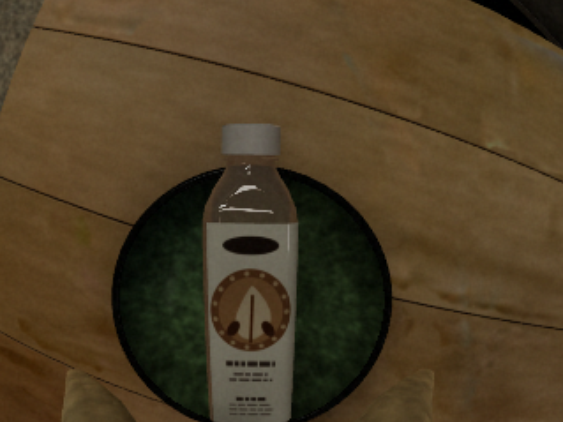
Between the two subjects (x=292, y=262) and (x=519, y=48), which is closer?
(x=292, y=262)

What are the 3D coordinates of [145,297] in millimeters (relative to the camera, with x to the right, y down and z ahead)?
(-103, 68, 274)

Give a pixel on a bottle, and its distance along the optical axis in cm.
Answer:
(233,218), 21.2 cm

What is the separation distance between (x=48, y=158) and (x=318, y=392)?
0.991 ft

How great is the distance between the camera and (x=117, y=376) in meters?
0.300

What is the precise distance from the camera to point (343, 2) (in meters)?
0.305

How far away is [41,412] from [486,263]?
45.9cm

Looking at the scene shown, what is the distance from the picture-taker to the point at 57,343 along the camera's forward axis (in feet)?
0.971

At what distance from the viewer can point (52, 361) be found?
296 mm

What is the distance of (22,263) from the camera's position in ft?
0.958

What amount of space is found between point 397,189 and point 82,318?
0.977 feet

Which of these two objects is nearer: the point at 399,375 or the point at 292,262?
the point at 292,262

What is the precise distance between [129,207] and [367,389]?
0.263m

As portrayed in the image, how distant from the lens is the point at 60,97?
0.953 feet

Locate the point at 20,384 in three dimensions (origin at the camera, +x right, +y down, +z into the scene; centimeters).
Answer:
(-25.9, 18.2, 29.4)

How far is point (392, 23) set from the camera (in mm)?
308

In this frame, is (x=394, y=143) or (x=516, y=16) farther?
(x=516, y=16)

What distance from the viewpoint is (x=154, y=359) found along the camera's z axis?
0.267m
